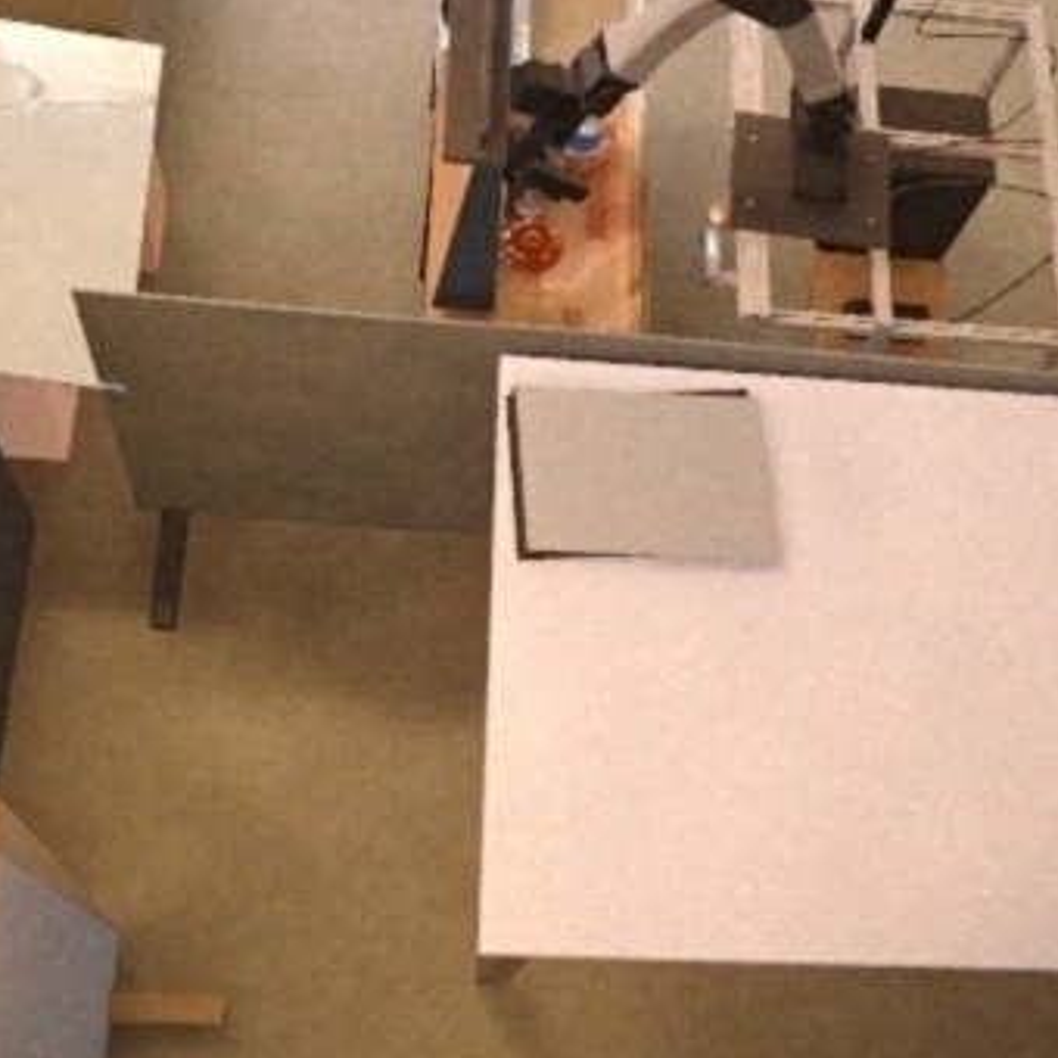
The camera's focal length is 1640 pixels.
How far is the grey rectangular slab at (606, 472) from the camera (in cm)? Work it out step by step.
True span ≈ 31.3 cm
Opposite edges: (510, 472), (770, 472)
Span in pixels = 770 - 510 = 260 px
Distance = focal length × true span / span in pixels = 1640 × 31.3 / 260 = 197.4 cm
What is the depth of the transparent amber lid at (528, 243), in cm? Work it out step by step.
True span ≈ 8.5 cm
Opposite edges: (509, 224), (551, 267)
Span in pixels = √((551 - 509)² + (267 - 224)²) = 60 px
Distance = focal length × true span / span in pixels = 1640 × 8.5 / 60 = 232.3 cm
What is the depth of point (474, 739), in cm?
251.4
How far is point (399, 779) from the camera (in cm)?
247.4
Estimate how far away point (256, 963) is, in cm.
234.5
